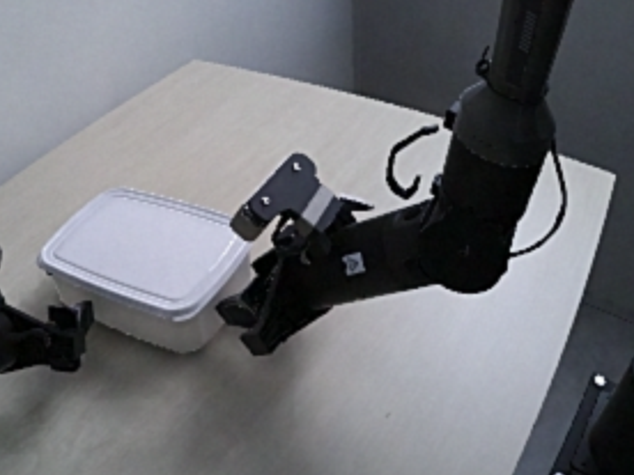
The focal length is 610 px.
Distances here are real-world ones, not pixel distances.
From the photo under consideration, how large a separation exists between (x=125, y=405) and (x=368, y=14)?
1289 millimetres

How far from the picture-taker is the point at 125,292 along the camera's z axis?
497 millimetres

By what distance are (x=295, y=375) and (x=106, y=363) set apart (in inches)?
6.65

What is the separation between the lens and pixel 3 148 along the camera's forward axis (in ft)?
2.371

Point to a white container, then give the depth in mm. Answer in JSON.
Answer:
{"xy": [152, 331], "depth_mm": 513}

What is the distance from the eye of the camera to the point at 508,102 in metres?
0.309

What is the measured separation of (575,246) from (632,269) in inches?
41.32

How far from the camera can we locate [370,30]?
1.536m

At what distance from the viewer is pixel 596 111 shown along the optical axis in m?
1.337

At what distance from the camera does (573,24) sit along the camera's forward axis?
1.248m

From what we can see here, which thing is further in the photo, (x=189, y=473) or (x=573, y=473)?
(x=189, y=473)

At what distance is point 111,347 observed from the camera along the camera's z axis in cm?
52.8

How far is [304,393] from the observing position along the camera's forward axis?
493 mm

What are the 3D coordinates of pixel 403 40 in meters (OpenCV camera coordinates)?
(0.230, -0.501, 1.505)

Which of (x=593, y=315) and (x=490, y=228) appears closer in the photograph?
(x=490, y=228)

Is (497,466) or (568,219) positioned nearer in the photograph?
(497,466)

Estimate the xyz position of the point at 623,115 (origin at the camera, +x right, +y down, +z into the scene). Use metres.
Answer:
(0.725, -0.287, 1.304)

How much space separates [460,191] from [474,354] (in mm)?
225
